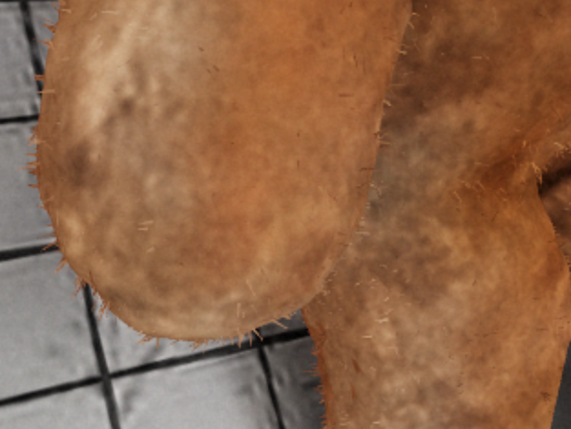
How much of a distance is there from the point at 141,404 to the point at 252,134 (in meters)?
0.117

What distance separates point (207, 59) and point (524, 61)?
0.231ft

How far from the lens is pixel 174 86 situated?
12.6 cm

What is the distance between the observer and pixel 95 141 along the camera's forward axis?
13.0 centimetres

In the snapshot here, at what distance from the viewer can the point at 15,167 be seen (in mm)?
224

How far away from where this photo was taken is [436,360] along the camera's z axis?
19.2 centimetres

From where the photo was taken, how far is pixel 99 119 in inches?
5.13

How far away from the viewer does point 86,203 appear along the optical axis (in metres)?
0.134

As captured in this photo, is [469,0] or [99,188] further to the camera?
[469,0]

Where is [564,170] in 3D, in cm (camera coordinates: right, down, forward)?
(7.8, -1.2, 23.1)

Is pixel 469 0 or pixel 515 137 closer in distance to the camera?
pixel 469 0

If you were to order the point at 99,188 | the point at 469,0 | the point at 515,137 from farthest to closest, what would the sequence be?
the point at 515,137 > the point at 469,0 > the point at 99,188

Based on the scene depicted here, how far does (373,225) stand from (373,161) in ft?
0.140

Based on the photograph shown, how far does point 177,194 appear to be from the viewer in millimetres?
128

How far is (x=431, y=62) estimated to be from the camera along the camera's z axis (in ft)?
0.538

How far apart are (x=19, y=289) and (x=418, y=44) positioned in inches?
4.87

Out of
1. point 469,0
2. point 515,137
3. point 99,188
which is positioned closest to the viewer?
point 99,188

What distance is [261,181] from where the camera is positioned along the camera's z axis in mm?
131

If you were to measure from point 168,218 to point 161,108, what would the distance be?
0.68 inches

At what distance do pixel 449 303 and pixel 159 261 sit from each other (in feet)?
0.268

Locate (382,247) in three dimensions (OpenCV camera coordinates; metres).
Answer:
(0.022, 0.008, 0.188)

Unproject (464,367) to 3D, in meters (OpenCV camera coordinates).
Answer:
(0.042, 0.036, 0.193)
